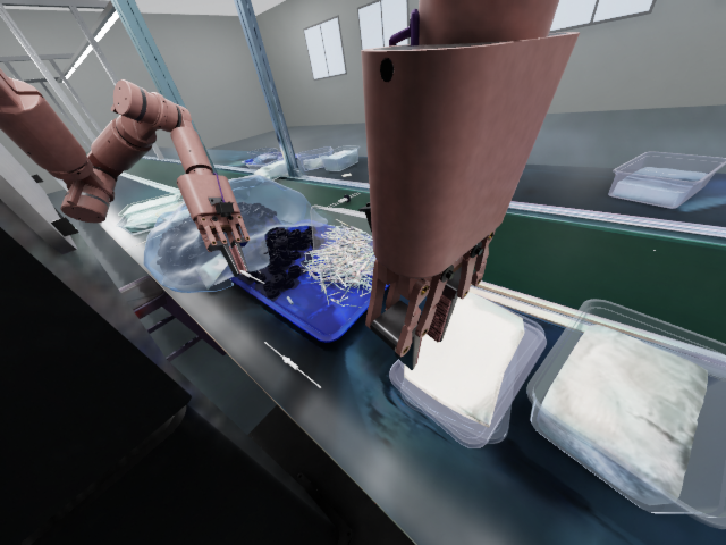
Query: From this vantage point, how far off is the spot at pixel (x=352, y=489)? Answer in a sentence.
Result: The z-distance from the camera to the spot at pixel (x=352, y=489) is 58.7 centimetres.
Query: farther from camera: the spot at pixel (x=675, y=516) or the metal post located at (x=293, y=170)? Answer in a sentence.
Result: For the spot at pixel (x=675, y=516) versus the metal post located at (x=293, y=170), the deeper object is the metal post located at (x=293, y=170).
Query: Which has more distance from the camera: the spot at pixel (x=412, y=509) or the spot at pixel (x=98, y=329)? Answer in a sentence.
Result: Of the two, the spot at pixel (x=98, y=329) and the spot at pixel (x=412, y=509), the farther is the spot at pixel (x=412, y=509).
